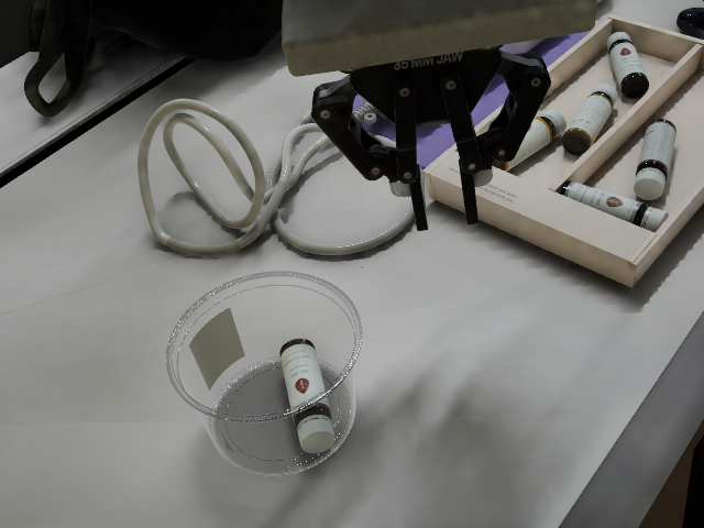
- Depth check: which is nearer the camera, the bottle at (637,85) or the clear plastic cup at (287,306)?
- the clear plastic cup
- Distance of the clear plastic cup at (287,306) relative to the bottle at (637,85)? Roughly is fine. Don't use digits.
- fifteen inches
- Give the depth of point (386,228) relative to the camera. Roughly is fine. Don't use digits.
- twenty-eight inches
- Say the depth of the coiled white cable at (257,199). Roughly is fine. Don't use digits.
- twenty-seven inches
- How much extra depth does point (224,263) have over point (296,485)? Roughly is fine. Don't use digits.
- six inches
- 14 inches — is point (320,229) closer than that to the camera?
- no
